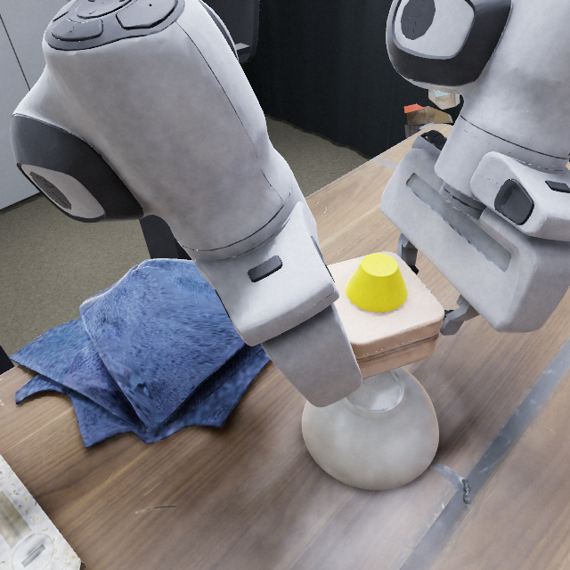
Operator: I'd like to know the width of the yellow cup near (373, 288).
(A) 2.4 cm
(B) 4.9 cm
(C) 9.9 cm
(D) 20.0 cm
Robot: (B)
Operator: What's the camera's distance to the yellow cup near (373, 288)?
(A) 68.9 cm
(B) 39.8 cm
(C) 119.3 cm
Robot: (B)
